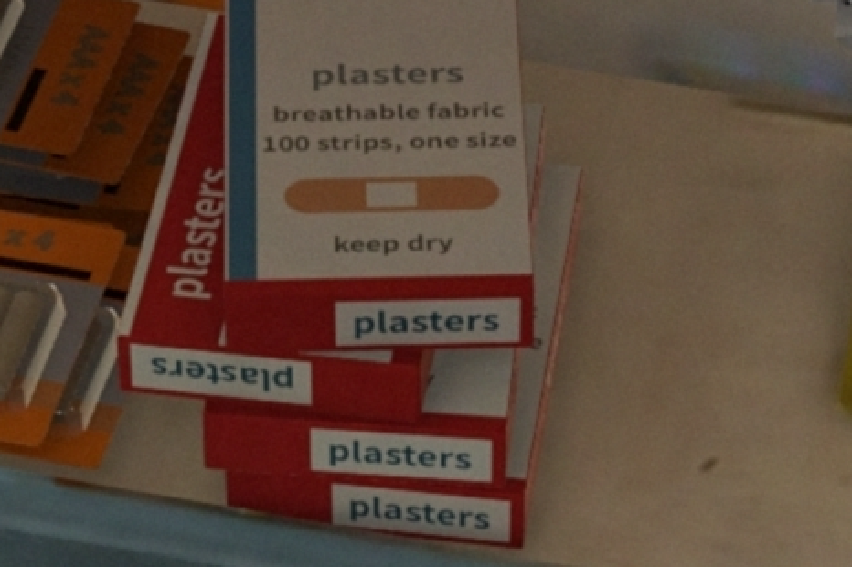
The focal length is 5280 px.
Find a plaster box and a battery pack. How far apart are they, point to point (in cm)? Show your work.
Plaster box: pixel (454, 427), depth ≈ 171.2 cm
Battery pack: pixel (21, 50), depth ≈ 185.9 cm
Gap in the image plane ≈ 19.9 cm
Depth gap = 185.9 - 171.2 = 14.7 cm
Distance = √(gap in the image plane² + depth gap²) = √(19.9² + 14.7²) = 24.7 cm
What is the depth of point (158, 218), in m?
1.744
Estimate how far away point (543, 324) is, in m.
1.786
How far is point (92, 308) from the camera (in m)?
1.781
